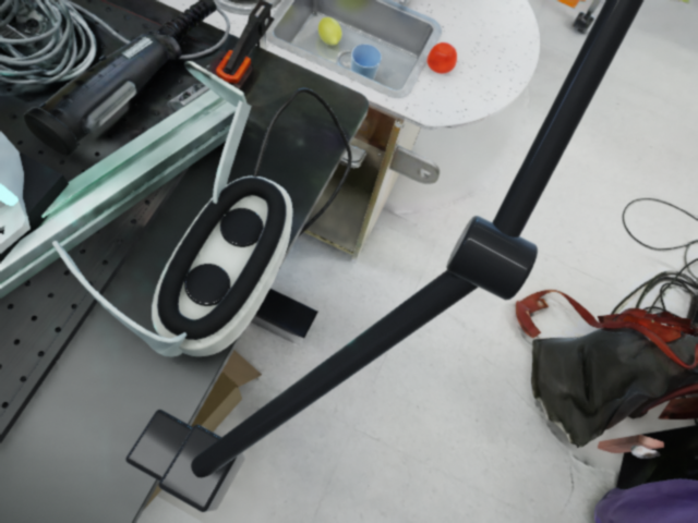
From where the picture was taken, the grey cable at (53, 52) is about 59.5 centimeters away.
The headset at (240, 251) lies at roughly 51.1 centimeters from the camera.
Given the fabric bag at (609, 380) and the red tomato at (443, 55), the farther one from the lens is the fabric bag.
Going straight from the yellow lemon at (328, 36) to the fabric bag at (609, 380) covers 79.6 centimeters.
